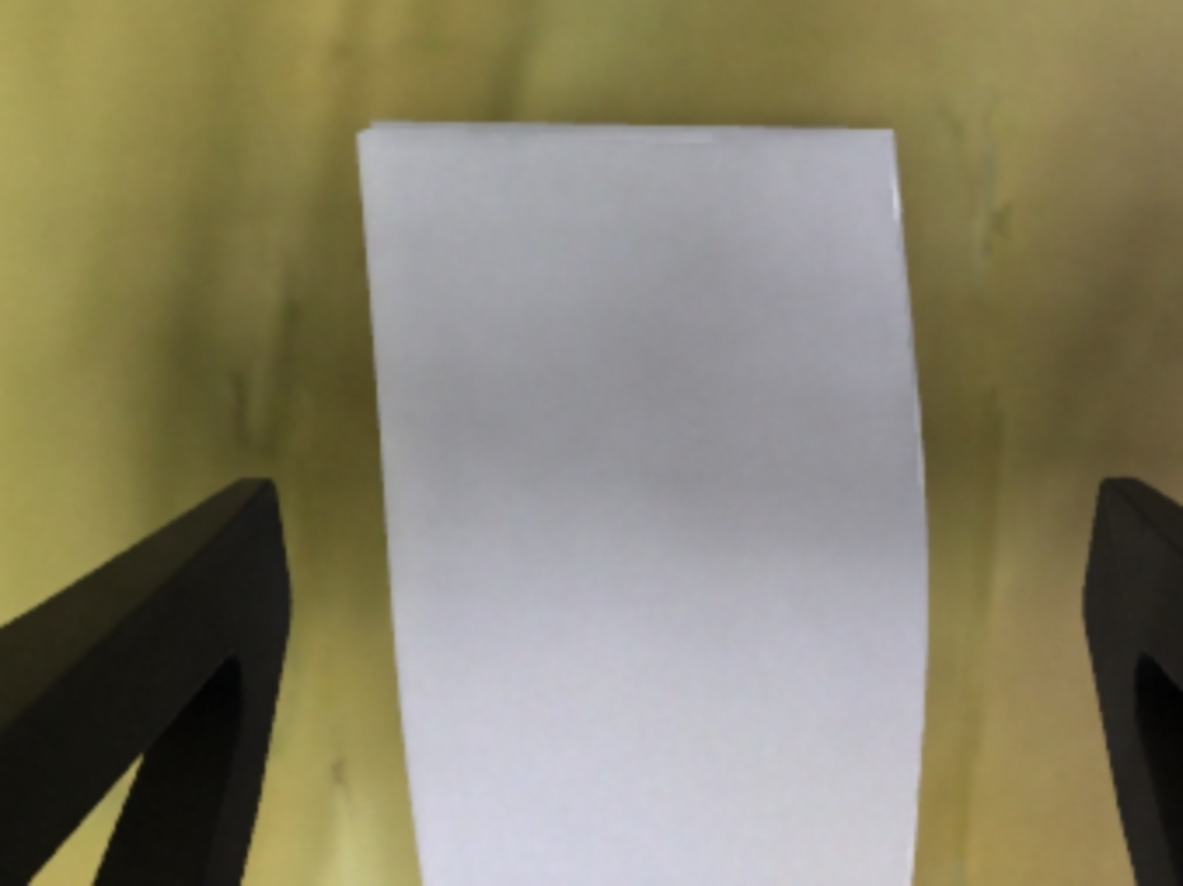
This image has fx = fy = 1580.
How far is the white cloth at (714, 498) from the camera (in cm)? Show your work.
True size: about 5.3 cm
Edge pixels: (388, 522), (924, 483)
Apparent size = sqrt((924 - 388)^2 + (522 - 483)^2) = 537 px
Depth = focal length * true size / apparent size = 1580 * 5.3 / 537 = 15.6 cm
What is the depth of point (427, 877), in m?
0.180
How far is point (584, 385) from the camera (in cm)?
14.9
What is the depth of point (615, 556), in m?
0.159
